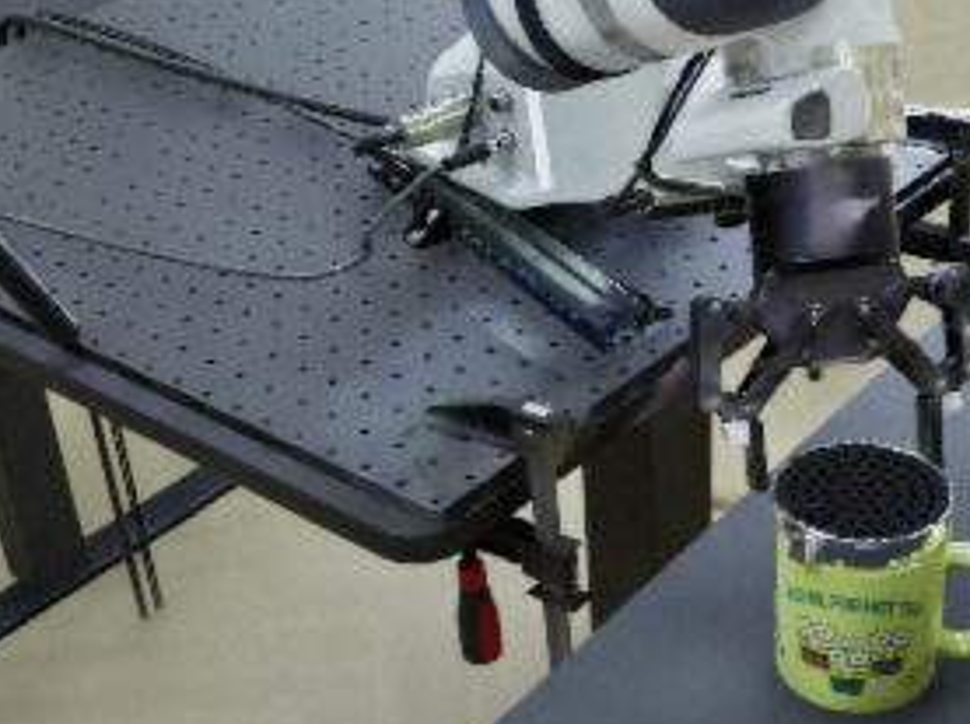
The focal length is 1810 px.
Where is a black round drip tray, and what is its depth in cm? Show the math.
Pixel: (870, 529)
Opposite edges: (773, 503), (952, 503)
Size in the image = 952 − 773 = 179 px
True size ≈ 8.8 cm
Distance = focal length × true size ÷ size in the image = 1810 × 8.8 ÷ 179 = 89.0 cm
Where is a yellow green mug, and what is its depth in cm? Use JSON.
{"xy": [863, 627], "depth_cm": 91.1}
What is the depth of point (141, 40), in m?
1.677
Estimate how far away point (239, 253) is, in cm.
136.3
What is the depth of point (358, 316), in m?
1.268
